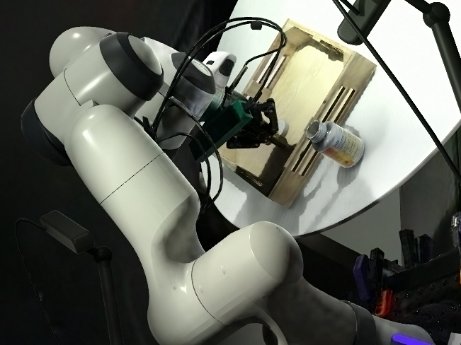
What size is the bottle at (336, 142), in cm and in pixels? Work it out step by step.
Actual size: about 10.3 cm
Endpoints: (308, 126), (360, 157)
Apparent size = sqrt((360 - 308)^2 + (157 - 126)^2) = 61 px
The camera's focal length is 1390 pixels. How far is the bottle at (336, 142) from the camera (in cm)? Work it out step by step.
Depth = focal length * actual size / apparent size = 1390 * 10.3 / 61 = 234.7 cm
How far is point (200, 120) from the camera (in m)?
2.42
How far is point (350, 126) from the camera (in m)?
2.42
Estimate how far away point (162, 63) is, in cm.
230.4
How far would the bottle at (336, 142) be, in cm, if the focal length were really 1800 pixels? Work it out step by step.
Depth = focal length * actual size / apparent size = 1800 * 10.3 / 61 = 303.9 cm
